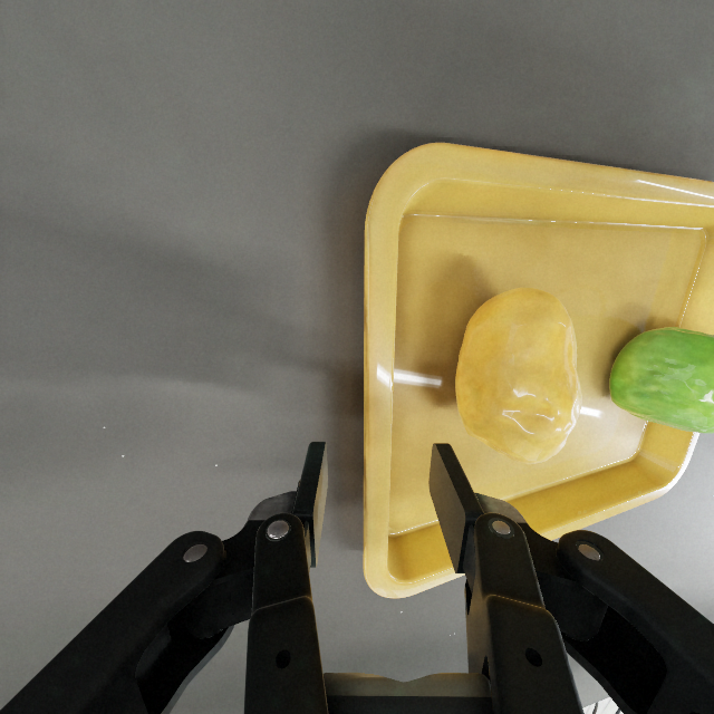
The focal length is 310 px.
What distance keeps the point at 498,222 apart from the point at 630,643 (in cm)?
18.4

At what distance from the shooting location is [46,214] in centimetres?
11.8

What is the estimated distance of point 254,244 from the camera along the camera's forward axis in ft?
0.476

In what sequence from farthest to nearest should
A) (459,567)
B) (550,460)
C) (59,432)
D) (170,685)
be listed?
(550,460)
(59,432)
(459,567)
(170,685)

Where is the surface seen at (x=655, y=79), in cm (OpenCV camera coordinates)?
(19.1, -17.7, 19.6)

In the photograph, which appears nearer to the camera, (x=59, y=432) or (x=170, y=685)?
(x=170, y=685)

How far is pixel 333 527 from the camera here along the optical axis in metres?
0.210

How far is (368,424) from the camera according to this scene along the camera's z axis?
15.7 centimetres

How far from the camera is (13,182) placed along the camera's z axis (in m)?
0.113

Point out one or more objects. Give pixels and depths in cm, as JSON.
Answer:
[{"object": "yellow potato", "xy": [532, 368], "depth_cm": 14.1}]

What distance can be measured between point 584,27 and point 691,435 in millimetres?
330

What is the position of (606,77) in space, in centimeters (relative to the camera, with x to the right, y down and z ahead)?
(14.9, -16.7, 18.4)

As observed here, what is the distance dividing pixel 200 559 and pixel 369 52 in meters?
0.201

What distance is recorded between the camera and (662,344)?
0.219 metres

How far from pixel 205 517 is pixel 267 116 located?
0.677 feet

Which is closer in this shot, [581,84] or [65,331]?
[65,331]

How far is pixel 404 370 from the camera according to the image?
188 millimetres

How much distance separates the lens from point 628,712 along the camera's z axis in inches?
2.49
